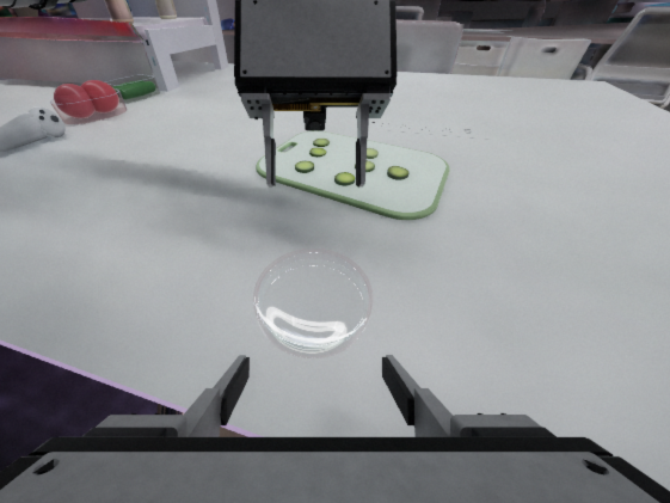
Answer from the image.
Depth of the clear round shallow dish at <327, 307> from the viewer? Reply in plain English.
The estimated depth of the clear round shallow dish at <327, 307> from the camera is 22.0 centimetres.
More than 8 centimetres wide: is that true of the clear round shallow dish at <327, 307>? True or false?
true
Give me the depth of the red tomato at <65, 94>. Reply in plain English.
From the lens, the red tomato at <65, 94> is about 57.4 centimetres away.
